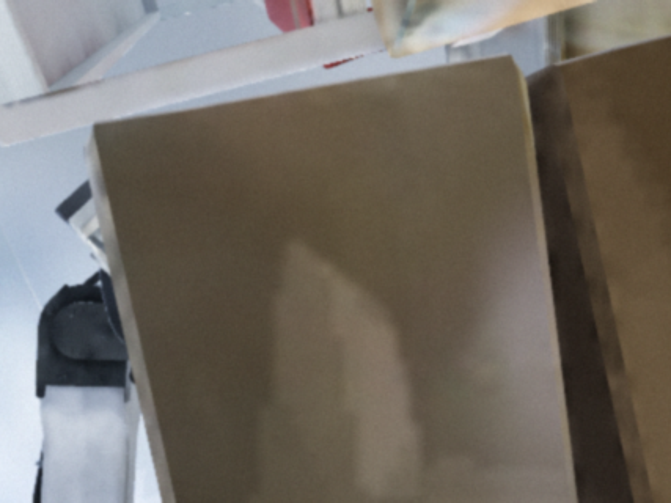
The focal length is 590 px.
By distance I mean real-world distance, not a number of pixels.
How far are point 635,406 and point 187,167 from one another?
3.78 inches

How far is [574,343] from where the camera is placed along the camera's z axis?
0.425 ft

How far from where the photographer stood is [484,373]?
0.281 ft

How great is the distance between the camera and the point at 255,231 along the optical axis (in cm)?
8.0

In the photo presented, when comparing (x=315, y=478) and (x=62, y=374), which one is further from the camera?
(x=62, y=374)

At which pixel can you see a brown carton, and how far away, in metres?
(288, 225), 0.080 metres

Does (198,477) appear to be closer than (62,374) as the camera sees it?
Yes

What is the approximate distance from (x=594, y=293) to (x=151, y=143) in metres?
0.087

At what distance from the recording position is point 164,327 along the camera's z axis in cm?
8.0

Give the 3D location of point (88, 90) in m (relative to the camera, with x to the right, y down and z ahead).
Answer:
(-0.251, -0.164, 0.595)

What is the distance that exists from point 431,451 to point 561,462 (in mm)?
21

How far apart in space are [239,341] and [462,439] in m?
0.035

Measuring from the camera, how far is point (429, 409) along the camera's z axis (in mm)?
85

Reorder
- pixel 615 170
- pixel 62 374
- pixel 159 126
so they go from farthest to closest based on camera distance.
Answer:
pixel 62 374, pixel 615 170, pixel 159 126

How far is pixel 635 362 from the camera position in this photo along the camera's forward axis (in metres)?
0.116

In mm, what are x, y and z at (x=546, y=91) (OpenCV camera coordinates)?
(39, -30, 112)

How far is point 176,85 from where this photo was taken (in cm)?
61.0

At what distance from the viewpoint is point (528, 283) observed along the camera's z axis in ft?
0.282
